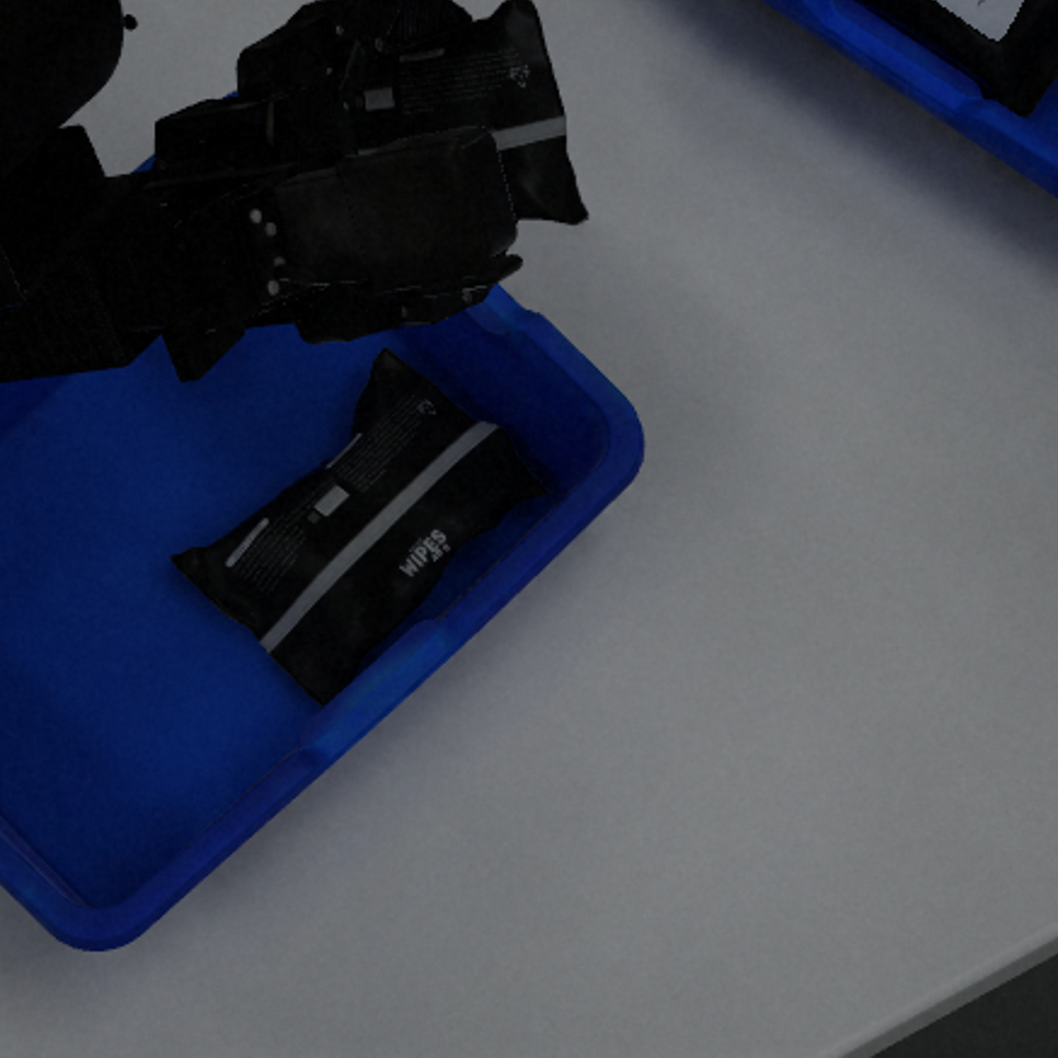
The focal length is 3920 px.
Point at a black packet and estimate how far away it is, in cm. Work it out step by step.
Position in the image: (378, 526)
Endpoints: (251, 630), (470, 416)
Apparent size = √((470 - 251)² + (630 - 416)²) = 306 px
Physical size ≈ 12.9 cm
Distance from the camera = focal length × physical size / apparent size = 3920 × 12.9 / 306 = 165.3 cm
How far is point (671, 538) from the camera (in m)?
1.657
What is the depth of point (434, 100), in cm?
145.5
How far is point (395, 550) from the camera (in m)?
1.616
